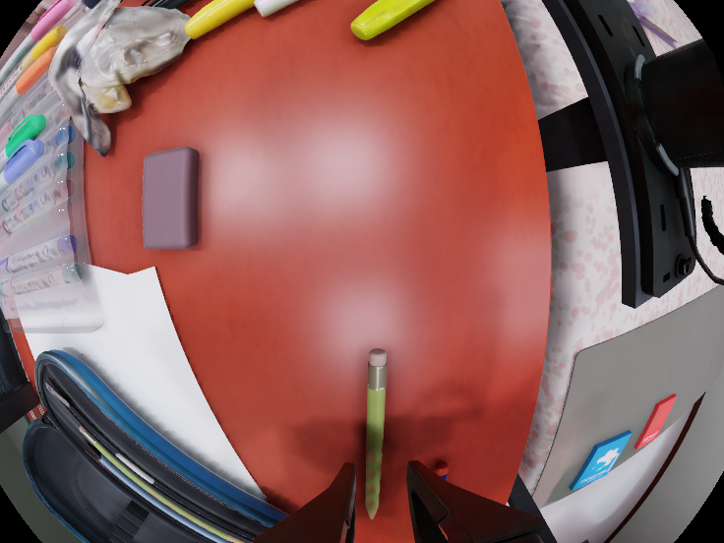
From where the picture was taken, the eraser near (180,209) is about 89 mm away.
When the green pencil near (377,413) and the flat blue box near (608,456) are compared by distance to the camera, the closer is the green pencil.
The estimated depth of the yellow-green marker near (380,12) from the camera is 76 mm.
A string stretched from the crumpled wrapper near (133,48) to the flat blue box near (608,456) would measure 1216 mm.
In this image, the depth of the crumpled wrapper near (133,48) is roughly 65 mm.
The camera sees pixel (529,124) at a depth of 96 mm.
